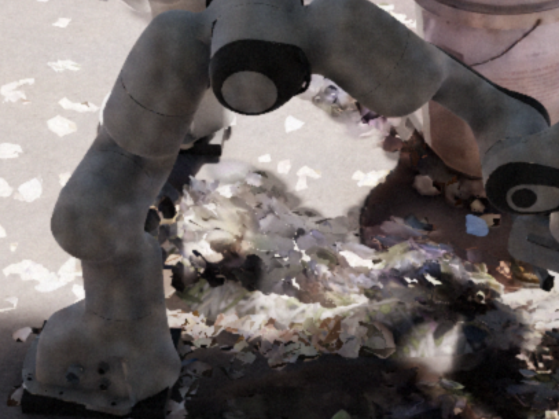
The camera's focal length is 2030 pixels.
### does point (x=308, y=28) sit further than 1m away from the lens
Yes.

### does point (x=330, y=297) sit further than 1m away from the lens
Yes.

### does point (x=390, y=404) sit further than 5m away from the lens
No.

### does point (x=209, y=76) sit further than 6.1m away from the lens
No.

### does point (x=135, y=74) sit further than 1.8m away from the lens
Yes.

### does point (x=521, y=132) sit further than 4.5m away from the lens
No.

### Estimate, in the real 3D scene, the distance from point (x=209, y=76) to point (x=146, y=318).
0.42m.

